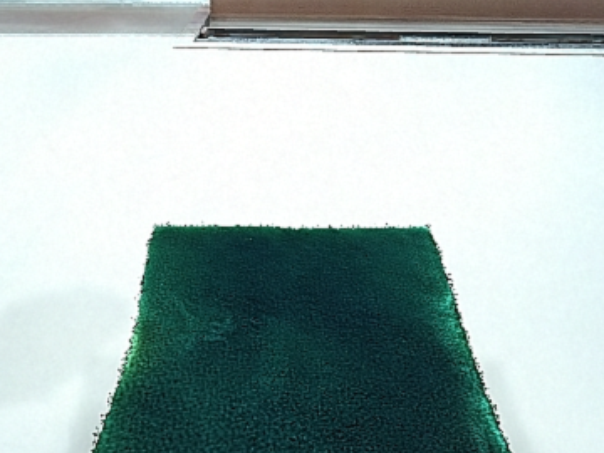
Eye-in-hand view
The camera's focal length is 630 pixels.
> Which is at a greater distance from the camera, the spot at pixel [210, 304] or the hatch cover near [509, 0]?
the hatch cover near [509, 0]
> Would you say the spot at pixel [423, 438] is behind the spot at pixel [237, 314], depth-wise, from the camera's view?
nope
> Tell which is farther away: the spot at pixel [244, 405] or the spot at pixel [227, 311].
the spot at pixel [227, 311]
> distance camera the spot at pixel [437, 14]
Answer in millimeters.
~555 mm
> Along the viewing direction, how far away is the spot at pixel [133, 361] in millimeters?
~115 mm
